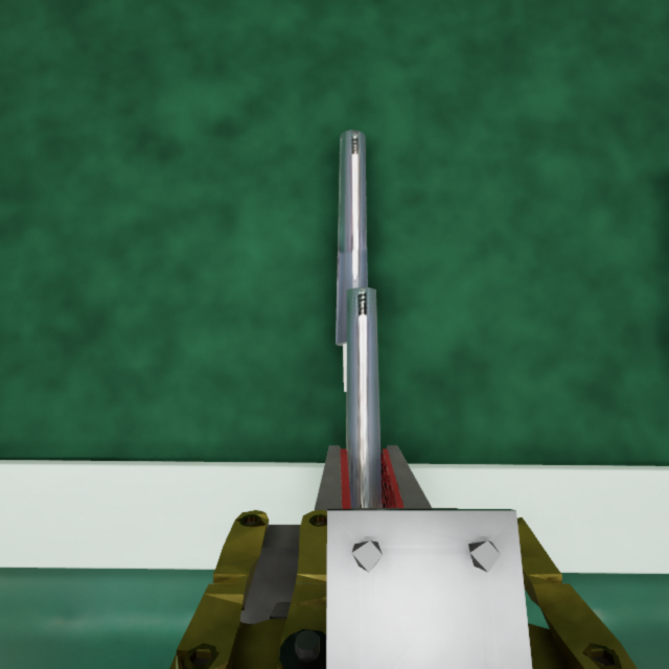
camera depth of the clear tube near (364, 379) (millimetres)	188
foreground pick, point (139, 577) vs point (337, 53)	point (139, 577)
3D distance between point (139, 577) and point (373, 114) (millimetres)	261
